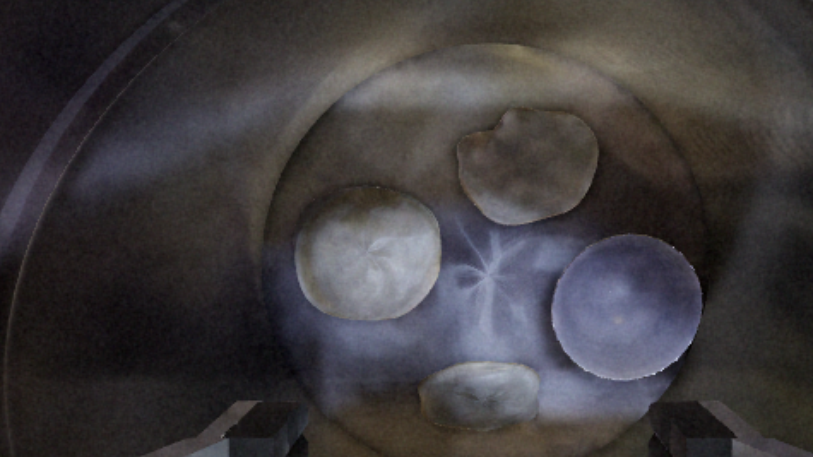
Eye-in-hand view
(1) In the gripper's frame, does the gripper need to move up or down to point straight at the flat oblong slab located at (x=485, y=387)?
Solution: down
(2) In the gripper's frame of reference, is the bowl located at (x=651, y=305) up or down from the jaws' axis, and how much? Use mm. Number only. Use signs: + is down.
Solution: +64
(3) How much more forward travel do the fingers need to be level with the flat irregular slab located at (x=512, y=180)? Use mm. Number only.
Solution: 331
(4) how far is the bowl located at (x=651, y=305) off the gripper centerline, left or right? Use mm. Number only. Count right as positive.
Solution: +186
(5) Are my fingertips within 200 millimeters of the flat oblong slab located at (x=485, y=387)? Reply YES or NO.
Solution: NO
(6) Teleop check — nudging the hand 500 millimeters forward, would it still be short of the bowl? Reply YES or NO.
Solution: NO
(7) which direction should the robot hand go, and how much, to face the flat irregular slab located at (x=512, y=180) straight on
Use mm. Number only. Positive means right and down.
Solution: [+41, -65]
